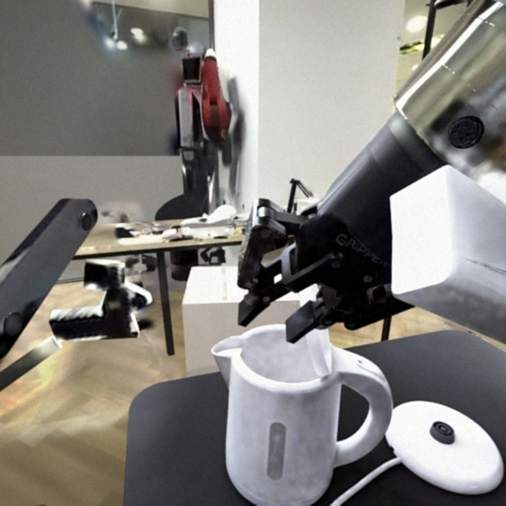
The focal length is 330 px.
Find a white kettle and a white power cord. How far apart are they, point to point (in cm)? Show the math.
White kettle: at (276, 371), depth ≈ 45.4 cm
White power cord: at (339, 501), depth ≈ 36.4 cm
Gap across the image ≈ 12.7 cm
Depth gap = 45.4 - 36.4 = 9.0 cm
Straight-line distance = sqrt(gap across the image^2 + depth gap^2) = sqrt(12.7^2 + 9.0^2) = 15.6 cm
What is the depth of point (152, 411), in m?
0.499
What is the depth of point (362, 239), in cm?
17.2
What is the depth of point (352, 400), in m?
0.525
